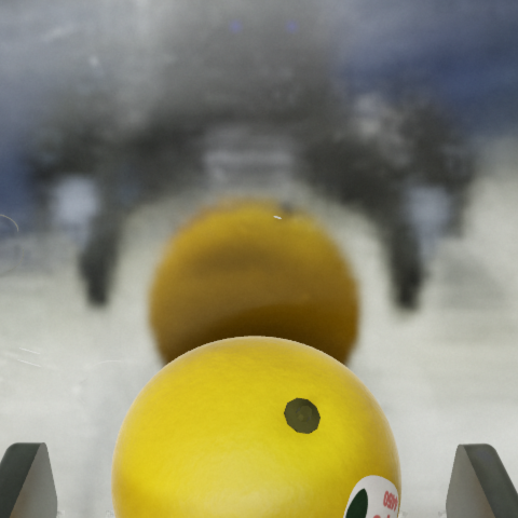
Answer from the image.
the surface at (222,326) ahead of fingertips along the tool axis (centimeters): 1.6
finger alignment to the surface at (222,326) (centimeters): left by 0.7, up by 1.7
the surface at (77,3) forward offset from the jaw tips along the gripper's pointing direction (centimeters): 0.6
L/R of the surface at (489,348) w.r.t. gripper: right
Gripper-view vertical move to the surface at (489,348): up
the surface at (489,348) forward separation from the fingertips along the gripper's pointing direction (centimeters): 1.6
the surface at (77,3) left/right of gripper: left
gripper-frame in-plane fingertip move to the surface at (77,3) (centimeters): left by 3.1, up by 9.1
